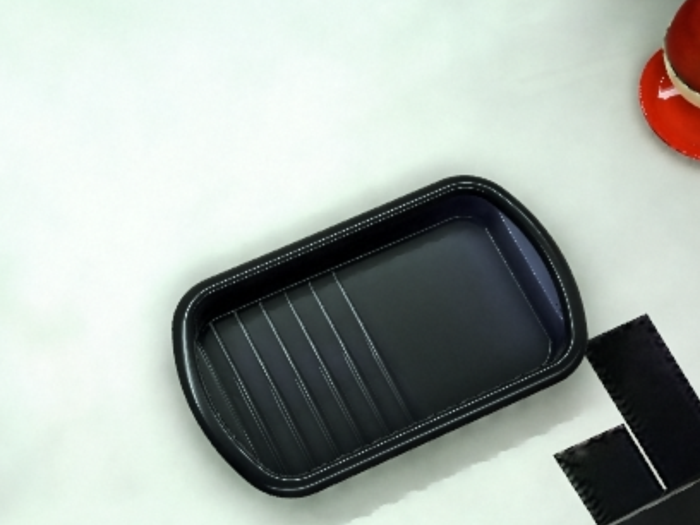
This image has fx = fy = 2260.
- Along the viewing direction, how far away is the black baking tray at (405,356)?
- 142 centimeters
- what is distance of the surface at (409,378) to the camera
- 141 centimeters
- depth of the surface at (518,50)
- 152 centimeters
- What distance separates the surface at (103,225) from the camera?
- 144 centimeters
